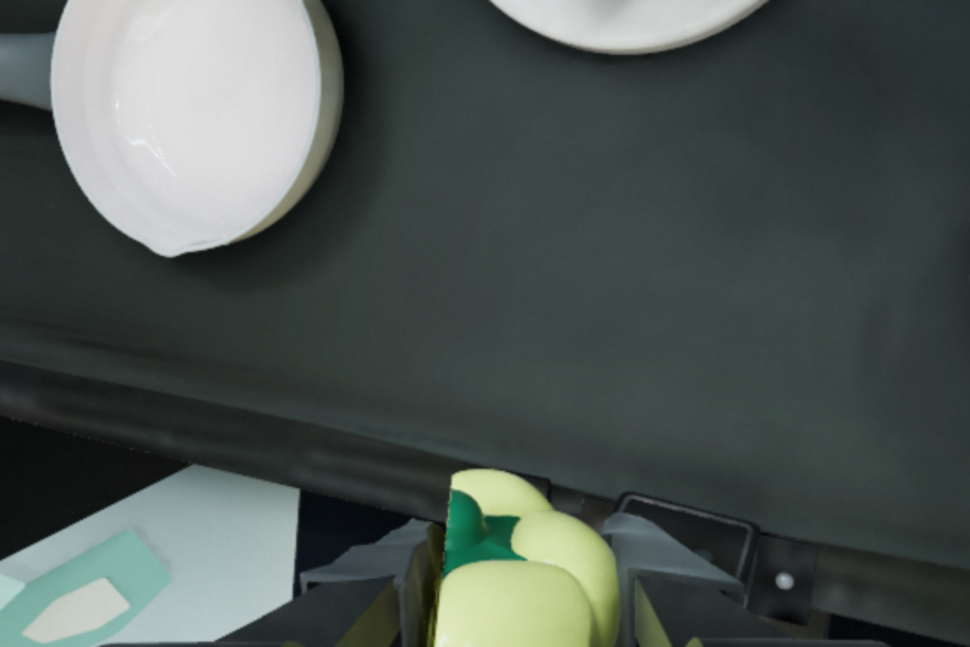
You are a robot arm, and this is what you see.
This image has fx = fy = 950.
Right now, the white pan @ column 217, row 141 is 27 cm from the gripper tips.
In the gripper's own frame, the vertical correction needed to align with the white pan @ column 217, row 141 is 7 cm up.
